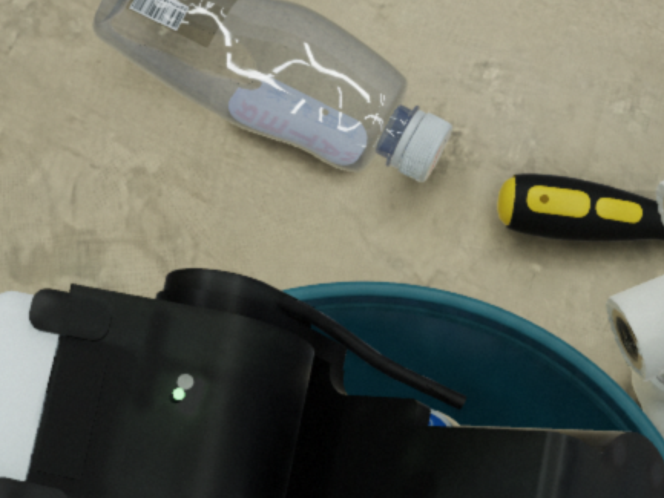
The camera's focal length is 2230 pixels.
> Camera distance of the spot at pixel 189,449? Reply in plain English.
Maybe 0.566 metres.
> Camera distance of the clear plastic bottle located at 336,80? Reply in plain English.
Maybe 1.043 metres.
> Camera distance of the spot at pixel 569,350? Reply in plain English.
Maybe 0.783 metres.
> Camera distance of the spot at pixel 71,399? Reply in plain English.
Maybe 0.569 metres.
> Camera distance of the spot at pixel 355,365? Reply in plain English.
Maybe 0.865 metres.
> Camera distance of the spot at pixel 111,409? Reply in plain English.
Maybe 0.569 metres.
> please estimate depth for the spot at pixel 631,302
Reply in plain English.
I'd say 0.908 metres.
